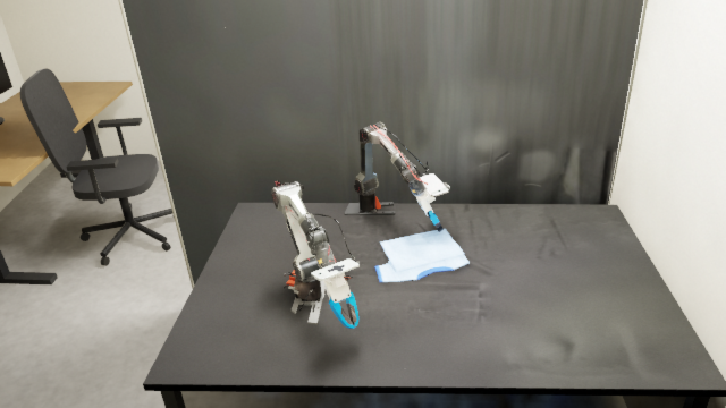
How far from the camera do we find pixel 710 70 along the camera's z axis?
6.288 ft

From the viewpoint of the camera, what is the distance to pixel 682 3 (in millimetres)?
2095

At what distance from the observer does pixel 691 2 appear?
2032 mm

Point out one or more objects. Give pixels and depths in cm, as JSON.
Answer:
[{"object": "polo shirt", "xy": [419, 252], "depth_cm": 247.8}]

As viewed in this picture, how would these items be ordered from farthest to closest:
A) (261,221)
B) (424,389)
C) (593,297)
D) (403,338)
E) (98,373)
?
(98,373), (261,221), (593,297), (403,338), (424,389)

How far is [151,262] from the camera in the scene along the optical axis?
3.750m

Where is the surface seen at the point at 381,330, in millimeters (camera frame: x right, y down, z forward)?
(65, 437, 2114)

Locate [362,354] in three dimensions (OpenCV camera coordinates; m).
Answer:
(-0.002, 0.496, 2.021)

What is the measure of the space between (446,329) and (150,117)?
166.0 cm

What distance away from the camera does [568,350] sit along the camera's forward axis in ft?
6.543

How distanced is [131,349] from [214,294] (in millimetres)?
1075

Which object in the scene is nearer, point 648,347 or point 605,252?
point 648,347

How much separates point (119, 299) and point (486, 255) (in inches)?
84.31

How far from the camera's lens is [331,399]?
9.113 feet

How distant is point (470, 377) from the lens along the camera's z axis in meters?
1.913

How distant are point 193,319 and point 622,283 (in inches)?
62.13

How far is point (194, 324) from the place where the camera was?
217.9 centimetres

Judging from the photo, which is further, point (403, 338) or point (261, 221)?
point (261, 221)
